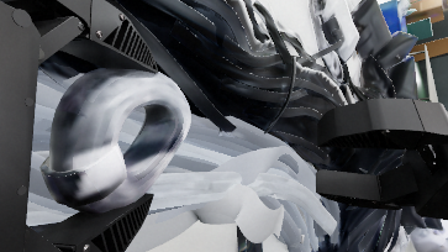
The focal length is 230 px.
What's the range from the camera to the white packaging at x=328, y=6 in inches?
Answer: 31.8in.
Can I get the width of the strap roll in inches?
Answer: 2.9in.
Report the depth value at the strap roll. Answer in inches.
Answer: 4.7in.
